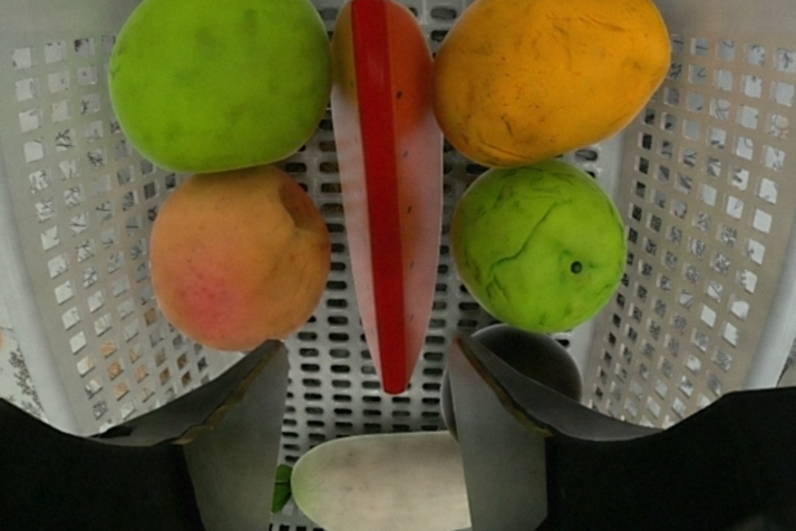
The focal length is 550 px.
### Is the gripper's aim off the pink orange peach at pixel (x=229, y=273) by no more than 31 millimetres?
No

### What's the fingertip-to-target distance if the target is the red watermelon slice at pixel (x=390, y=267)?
50 millimetres

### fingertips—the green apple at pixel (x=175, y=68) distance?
93 millimetres

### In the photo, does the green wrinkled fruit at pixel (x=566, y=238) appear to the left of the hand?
No

